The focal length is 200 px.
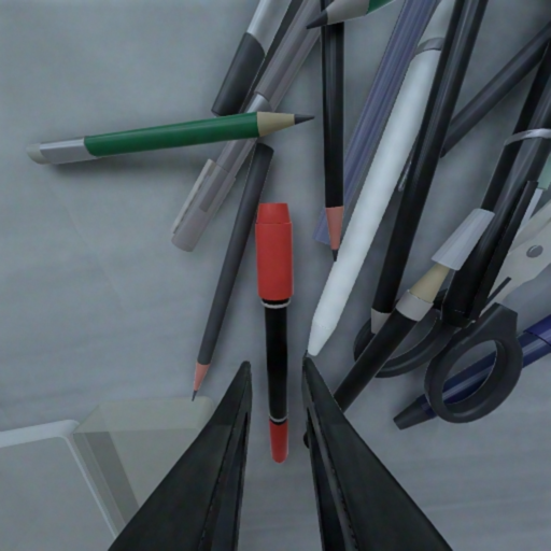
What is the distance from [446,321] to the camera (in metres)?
0.08

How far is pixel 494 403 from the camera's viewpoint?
8.8 centimetres

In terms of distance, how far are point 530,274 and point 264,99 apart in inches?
4.63

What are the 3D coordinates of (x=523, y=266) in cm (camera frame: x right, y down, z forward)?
(9.5, -0.4, 7.7)

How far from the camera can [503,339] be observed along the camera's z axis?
8.2 centimetres

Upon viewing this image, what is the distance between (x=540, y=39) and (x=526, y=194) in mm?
51

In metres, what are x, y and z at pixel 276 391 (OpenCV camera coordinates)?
(0.000, 0.057, 0.099)

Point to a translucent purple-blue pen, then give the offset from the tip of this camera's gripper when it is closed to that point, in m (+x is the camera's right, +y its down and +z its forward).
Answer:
[421, 12], offset (0.043, -0.124, -0.038)

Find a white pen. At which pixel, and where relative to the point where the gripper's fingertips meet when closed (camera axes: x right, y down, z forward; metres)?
(323, 320), offset (0.021, -0.025, -0.009)

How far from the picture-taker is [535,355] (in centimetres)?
9.3

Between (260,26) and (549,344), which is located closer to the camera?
(260,26)

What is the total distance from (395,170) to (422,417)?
0.400 ft

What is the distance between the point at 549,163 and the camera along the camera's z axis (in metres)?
0.07

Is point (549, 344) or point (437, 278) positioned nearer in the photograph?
point (437, 278)

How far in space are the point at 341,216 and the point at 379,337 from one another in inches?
2.05

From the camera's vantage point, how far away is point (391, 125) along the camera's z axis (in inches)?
2.78

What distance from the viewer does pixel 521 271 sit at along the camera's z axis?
0.08m

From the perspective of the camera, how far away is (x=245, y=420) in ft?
0.27
